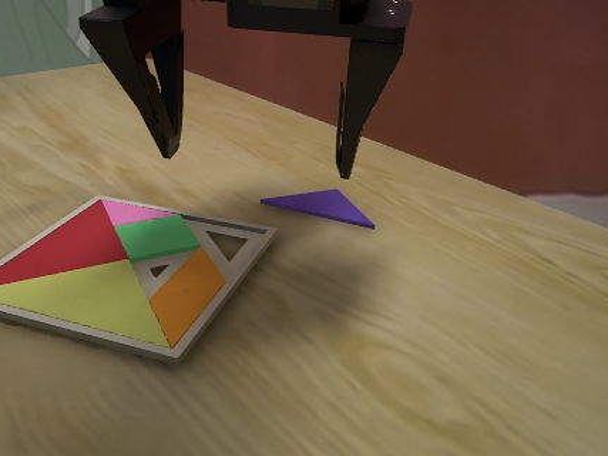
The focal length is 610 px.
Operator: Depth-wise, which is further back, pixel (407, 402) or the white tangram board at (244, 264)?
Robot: white tangram board at (244, 264)
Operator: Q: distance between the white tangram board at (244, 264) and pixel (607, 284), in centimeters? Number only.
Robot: 19.9
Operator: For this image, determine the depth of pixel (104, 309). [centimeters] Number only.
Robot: 28.9
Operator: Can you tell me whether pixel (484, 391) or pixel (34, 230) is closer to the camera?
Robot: pixel (484, 391)
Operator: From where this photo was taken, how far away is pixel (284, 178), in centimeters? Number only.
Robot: 45.0
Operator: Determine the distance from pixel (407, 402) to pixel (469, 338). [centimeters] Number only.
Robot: 5.7
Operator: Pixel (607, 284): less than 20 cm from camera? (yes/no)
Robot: no
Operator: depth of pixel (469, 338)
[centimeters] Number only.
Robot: 29.3
